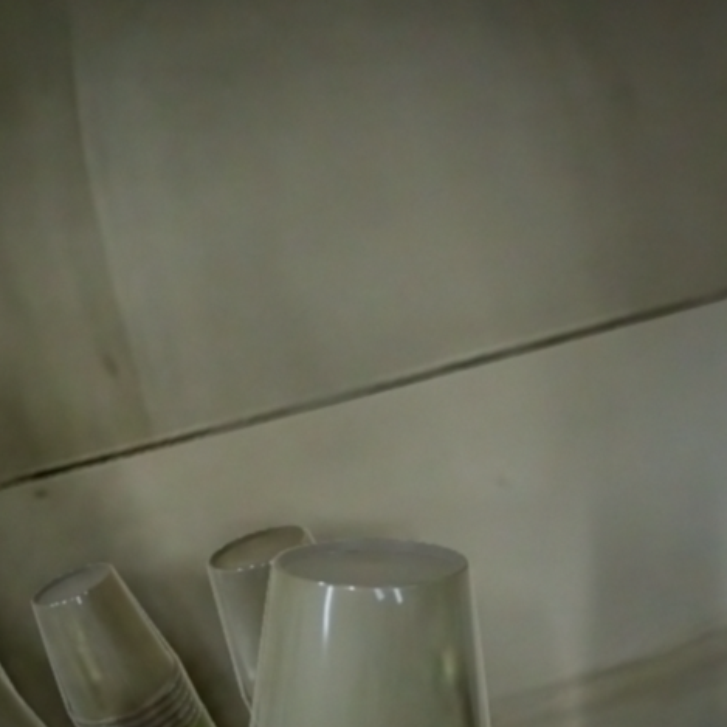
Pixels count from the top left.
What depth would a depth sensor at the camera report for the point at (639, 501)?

0.209 meters

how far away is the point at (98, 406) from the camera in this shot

0.244 meters

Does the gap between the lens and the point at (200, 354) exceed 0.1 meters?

yes

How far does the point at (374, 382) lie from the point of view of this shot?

0.220 meters

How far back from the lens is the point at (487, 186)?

0.201 meters

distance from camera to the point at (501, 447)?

0.215 meters

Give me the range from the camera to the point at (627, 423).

0.205 meters

